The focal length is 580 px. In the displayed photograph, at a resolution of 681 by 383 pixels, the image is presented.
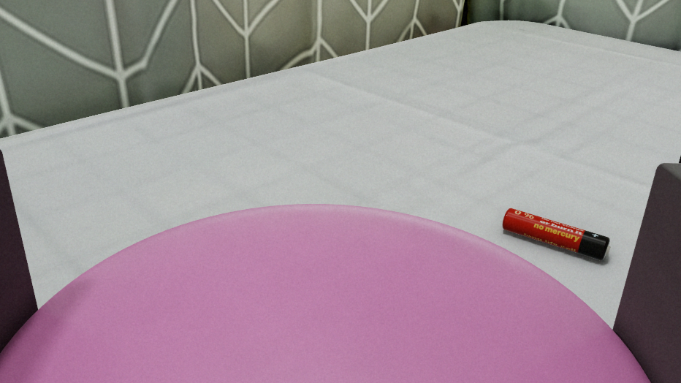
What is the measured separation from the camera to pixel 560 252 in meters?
0.252

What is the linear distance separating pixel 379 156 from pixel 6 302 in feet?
0.903

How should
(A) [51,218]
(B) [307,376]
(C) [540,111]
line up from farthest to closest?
(C) [540,111] → (A) [51,218] → (B) [307,376]

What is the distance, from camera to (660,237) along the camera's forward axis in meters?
0.062

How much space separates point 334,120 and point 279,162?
0.229ft

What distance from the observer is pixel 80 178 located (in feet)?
0.978

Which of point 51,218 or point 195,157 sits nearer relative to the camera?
point 51,218

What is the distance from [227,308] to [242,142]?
0.291 m

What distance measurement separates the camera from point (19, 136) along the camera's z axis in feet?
1.122

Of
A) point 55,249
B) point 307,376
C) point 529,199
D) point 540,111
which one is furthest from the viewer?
point 540,111

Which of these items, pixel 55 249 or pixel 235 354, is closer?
pixel 235 354

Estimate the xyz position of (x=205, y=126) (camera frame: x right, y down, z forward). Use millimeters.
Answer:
(-84, -41, 363)

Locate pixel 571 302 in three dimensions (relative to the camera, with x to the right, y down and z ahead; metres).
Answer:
(0.028, 0.014, 0.072)

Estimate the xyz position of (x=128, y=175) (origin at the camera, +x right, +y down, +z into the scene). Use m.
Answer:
(-0.111, -0.009, 0.303)

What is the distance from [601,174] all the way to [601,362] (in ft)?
0.929

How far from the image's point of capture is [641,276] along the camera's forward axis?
6.6 centimetres

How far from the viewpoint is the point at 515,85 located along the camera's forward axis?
0.451 m

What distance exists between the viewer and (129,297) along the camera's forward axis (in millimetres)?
64

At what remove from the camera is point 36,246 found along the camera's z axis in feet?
0.801

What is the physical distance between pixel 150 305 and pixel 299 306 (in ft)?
0.053

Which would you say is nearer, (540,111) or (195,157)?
(195,157)

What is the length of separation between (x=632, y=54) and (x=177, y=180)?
442 millimetres

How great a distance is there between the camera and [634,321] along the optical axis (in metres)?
0.067
